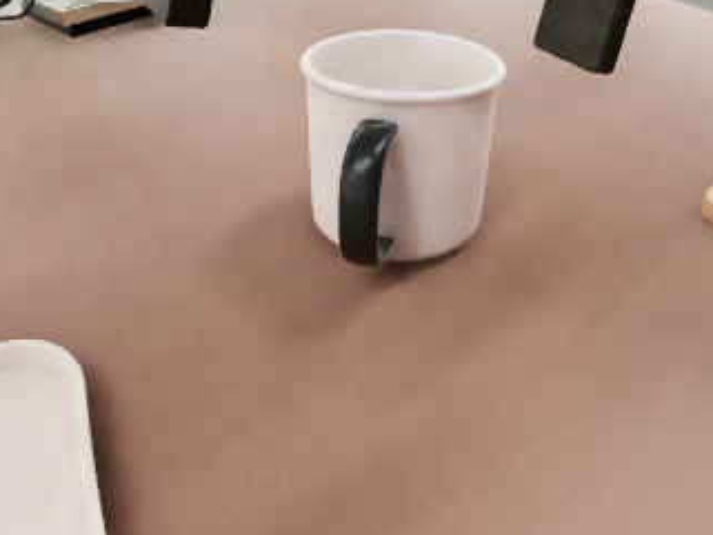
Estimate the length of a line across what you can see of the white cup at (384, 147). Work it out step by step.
Real size: about 8.3 cm
Opposite edges: (311, 154), (490, 138)
Apparent size = sqrt((490 - 311)^2 + (154 - 138)^2) = 180 px
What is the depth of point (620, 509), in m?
0.201
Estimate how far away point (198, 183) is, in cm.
36.5
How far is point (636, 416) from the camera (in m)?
0.237
